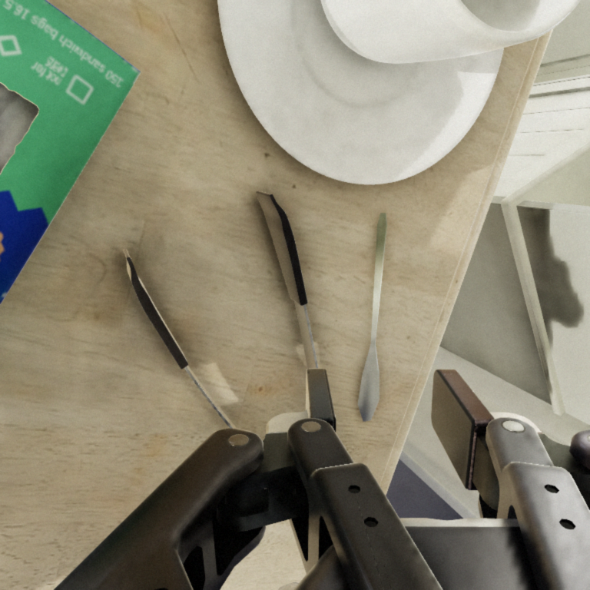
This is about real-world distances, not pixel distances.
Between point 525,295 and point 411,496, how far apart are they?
4.856ft

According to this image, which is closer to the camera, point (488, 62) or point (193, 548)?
point (193, 548)

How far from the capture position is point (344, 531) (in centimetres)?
7.9

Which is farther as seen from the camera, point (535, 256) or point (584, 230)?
point (535, 256)

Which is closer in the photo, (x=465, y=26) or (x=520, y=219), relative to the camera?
(x=465, y=26)

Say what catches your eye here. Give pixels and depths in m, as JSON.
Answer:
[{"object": "metal utensil", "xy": [368, 380], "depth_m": 0.346}]

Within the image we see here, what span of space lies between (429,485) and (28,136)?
66.2 cm

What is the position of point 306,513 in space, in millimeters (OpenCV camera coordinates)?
(3, 54, 118)

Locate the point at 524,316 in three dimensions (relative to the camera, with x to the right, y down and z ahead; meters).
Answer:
(0.265, 0.025, 0.546)

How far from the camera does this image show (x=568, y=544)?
0.08m

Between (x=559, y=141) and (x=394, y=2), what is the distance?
46.4 centimetres

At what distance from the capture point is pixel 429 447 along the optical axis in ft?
2.22

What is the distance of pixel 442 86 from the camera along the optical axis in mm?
296

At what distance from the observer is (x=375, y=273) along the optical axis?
32.5 centimetres

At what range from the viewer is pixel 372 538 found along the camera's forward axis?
7.7 cm

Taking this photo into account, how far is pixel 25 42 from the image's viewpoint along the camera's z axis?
0.15m

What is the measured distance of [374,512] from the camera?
8.3 cm

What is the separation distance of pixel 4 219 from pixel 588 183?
0.53 metres
